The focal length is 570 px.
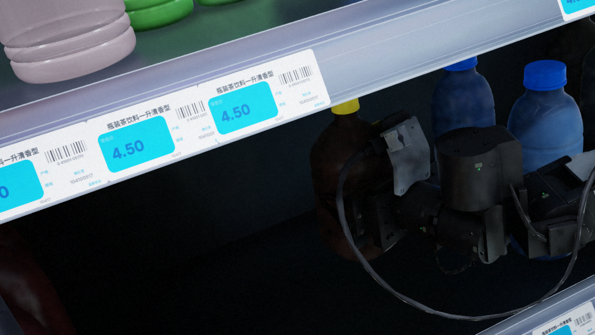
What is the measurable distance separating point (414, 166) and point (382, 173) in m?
0.06

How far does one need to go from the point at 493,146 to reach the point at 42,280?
43.2cm

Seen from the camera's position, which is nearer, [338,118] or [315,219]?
[338,118]

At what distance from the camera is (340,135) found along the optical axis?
629 millimetres

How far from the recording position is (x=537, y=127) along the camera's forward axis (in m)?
0.61

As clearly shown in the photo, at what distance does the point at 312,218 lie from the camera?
0.88m

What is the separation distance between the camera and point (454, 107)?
705 millimetres

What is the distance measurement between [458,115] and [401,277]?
8.51 inches

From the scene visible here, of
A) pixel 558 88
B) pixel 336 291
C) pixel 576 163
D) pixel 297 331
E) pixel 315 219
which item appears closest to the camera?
pixel 576 163

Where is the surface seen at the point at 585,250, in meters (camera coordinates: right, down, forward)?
(0.355, 0.102, 0.699)

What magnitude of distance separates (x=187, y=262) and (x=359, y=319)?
0.29m

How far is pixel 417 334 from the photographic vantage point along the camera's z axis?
63.5cm

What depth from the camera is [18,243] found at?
59.6cm

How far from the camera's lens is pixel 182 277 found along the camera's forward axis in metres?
0.81

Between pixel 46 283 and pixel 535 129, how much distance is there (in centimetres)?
52.3

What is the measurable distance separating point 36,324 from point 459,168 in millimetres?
381

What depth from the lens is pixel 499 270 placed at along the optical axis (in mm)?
697

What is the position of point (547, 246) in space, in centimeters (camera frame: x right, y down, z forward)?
(23.2, 7.3, 52.8)

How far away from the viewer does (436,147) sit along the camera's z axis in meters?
0.52

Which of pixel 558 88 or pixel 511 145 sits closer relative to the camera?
pixel 511 145

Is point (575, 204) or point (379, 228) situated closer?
point (575, 204)

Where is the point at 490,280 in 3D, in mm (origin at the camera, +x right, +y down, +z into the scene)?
(233, 136, 686)

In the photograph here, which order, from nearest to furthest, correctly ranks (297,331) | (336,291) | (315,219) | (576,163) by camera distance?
(576,163) → (297,331) → (336,291) → (315,219)
